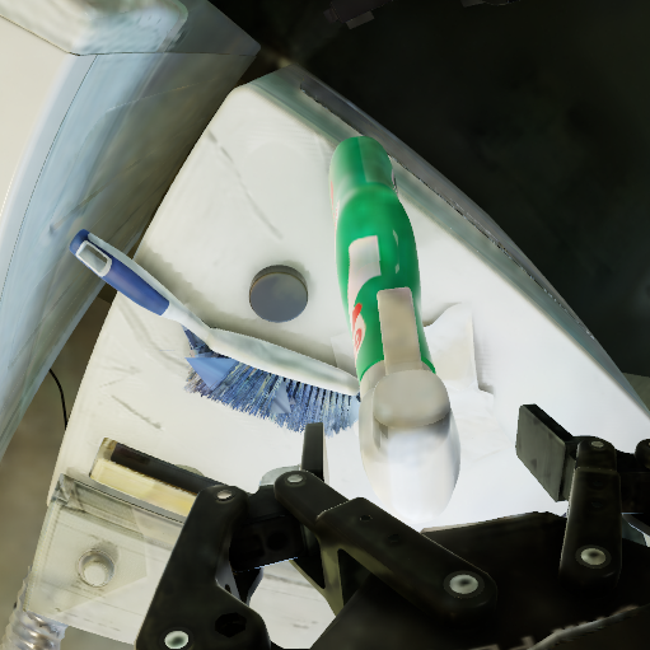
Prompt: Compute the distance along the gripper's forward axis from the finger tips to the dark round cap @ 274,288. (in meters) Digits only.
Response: 0.221

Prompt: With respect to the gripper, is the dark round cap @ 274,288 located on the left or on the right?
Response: left

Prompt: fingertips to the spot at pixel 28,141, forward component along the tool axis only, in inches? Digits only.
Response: 3.5

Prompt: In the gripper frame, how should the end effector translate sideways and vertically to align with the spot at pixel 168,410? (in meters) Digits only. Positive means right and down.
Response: -0.212, 0.099

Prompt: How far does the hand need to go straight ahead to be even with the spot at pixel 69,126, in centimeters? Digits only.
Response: 13.6

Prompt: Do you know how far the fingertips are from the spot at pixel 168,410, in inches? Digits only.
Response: 14.4

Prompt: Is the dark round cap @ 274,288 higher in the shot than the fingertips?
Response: yes

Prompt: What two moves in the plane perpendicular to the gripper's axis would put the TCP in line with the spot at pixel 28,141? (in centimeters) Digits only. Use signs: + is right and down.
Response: -22.2, -14.8

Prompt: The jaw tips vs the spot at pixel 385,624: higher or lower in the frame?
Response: higher

